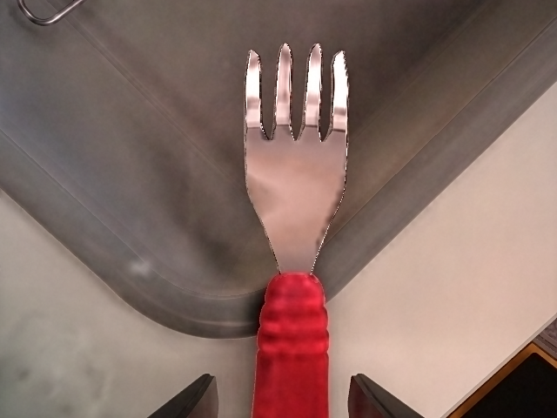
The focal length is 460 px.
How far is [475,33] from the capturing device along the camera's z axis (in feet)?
0.503

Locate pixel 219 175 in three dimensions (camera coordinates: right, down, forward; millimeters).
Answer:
(-23, -13, 178)

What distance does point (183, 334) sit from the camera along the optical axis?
0.124 m

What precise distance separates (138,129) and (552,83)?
123mm

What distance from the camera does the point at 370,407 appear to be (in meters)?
0.083

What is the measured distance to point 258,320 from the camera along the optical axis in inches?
4.63

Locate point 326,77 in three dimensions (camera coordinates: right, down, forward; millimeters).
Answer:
(18, -50, 177)

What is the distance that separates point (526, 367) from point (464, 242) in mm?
694

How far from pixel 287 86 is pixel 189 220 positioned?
0.054 metres

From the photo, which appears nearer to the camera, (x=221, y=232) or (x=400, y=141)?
(x=400, y=141)

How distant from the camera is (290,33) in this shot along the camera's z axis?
17.5 centimetres

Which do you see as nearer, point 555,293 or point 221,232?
point 555,293

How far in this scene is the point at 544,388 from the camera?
640 mm

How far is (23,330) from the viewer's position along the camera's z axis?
0.124 m

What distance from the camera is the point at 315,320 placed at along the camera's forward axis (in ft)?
0.361

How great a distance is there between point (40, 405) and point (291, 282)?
0.258 ft

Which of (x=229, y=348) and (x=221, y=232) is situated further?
(x=221, y=232)
